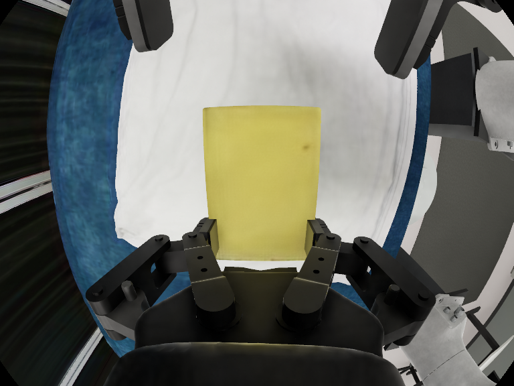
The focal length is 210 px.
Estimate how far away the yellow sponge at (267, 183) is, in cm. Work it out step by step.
Actual span ≈ 7.0 cm
Opposite edges: (205, 183), (318, 183)
Span in the image = 318 - 205 = 113 px
Distance from the camera = focal length · actual span / span in the image = 210 · 7.0 / 113 = 13.0 cm
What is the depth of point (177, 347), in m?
0.025
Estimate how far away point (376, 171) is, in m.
0.233
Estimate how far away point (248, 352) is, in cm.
2.4
